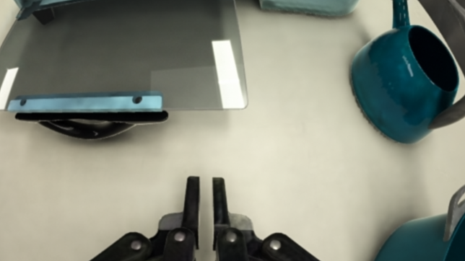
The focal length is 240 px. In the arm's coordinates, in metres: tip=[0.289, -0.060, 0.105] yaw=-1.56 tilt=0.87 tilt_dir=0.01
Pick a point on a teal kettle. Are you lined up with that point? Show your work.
Teal kettle: at (396, 99)
Spot straight below the gripper: (205, 194)
Offset right in the picture ≈ 0.165 m
Offset up in the picture ≈ 0.061 m
Picture right, in the arm's axes = (cos(yaw), sin(yaw)) = (cos(-1.56), sin(-1.56)) = (0.011, -1.000)
Picture up, in the arm's axes = (-sin(yaw), cos(yaw)) = (1.000, 0.011)
Move = offset right × picture right + offset up × picture up = 0.165 × (0.011, -1.000) + 0.061 × (1.000, 0.011) = (0.063, -0.164) m
New position = tip + move = (0.289, -0.060) + (0.063, -0.164) = (0.352, -0.224) m
Length of the move = √(0.063² + (-0.164)²) = 0.176 m
Lined up (within 0.02 m)? 0.176 ≥ 0.02, so no
